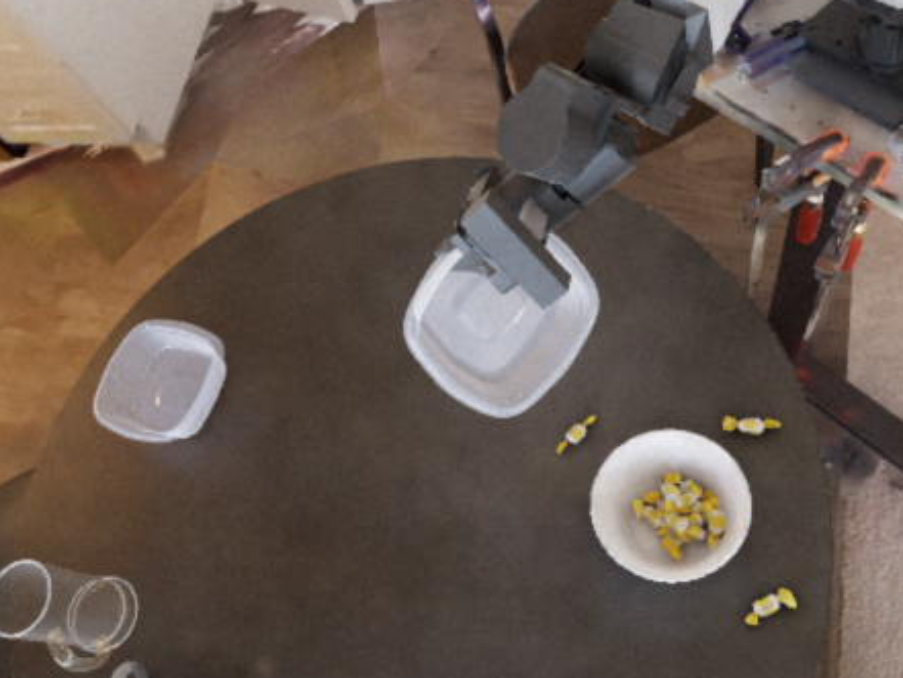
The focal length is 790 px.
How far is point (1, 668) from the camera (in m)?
1.385
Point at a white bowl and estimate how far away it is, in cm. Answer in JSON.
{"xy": [639, 472], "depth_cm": 89.8}
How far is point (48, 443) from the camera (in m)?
1.166
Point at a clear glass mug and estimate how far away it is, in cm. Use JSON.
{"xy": [74, 601], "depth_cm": 93.0}
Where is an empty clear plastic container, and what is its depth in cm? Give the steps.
Pixel: (158, 398)
Opposite edges: (133, 439), (190, 323)
Span in pixels = √((190 − 133)² + (439 − 323)²) = 129 px
True span ≈ 17.8 cm
Depth = focal length × true span / span in pixels = 790 × 17.8 / 129 = 109.0 cm
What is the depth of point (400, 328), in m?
1.077
